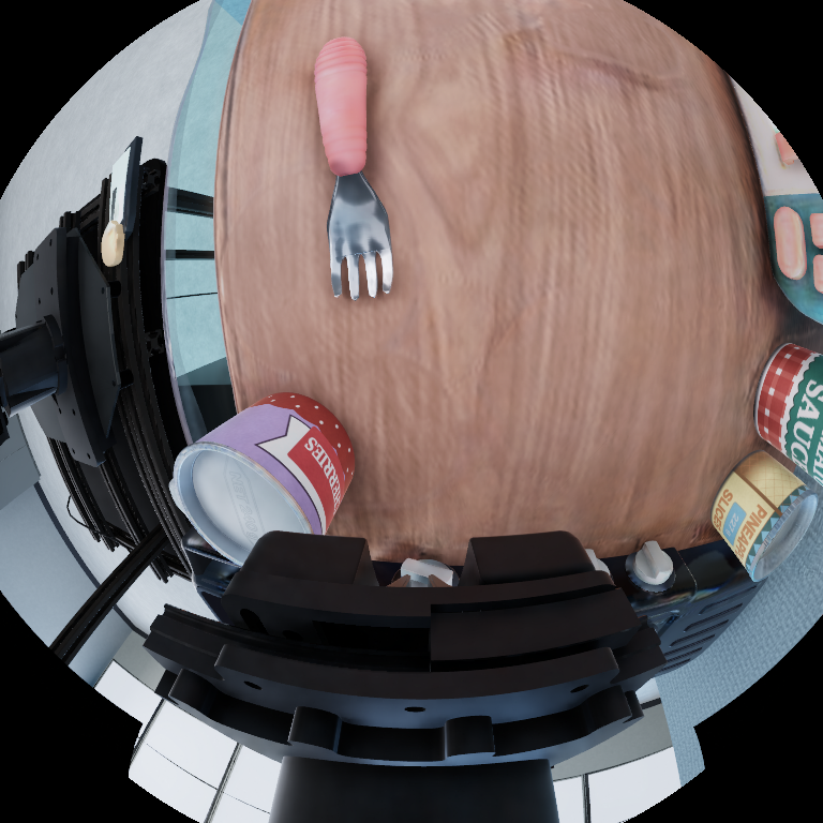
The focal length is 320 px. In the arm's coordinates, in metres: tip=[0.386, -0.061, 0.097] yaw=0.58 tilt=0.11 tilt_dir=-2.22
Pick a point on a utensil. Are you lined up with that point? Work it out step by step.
Utensil: at (347, 106)
Where the gripper would land: (424, 545)
Offset right in the image ≈ -0.026 m
Offset up in the image ≈ 0.213 m
Image right, in the arm's axes = (cos(yaw), sin(yaw)) = (cos(0.58), sin(0.58)) = (0.836, 0.548)
Image up, in the arm's axes = (-sin(yaw), cos(yaw)) = (-0.548, 0.836)
Move = offset right × image right + offset up × image up = -0.026 × (0.836, 0.548) + 0.213 × (-0.548, 0.836) = (-0.138, 0.164) m
Goal = tip + move = (0.386, -0.061) + (-0.138, 0.164) = (0.248, 0.103) m
Length of the move = √((-0.138)² + 0.164²) = 0.214 m
Lined up (within 0.02 m)? 0.214 ≥ 0.02, so no
